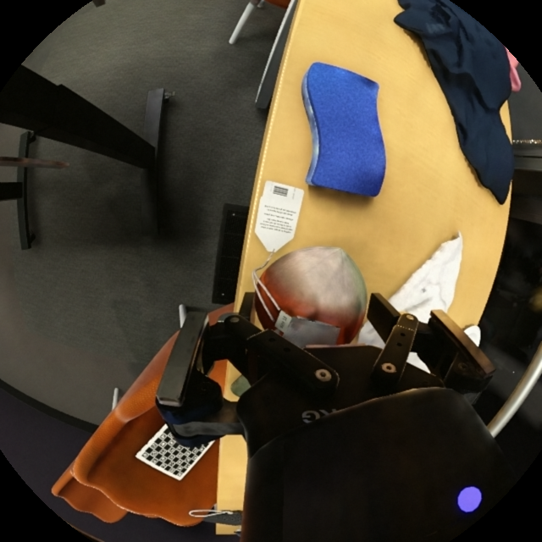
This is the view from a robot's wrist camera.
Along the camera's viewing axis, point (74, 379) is ninety-six centimetres out.
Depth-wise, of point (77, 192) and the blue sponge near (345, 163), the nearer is the blue sponge near (345, 163).
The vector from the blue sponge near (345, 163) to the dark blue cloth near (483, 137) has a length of twenty-five centimetres.
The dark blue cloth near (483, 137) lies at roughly sixteen centimetres from the camera.
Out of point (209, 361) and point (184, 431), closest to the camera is point (184, 431).
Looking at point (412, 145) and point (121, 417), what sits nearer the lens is point (412, 145).
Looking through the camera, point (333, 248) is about thirteen centimetres away.
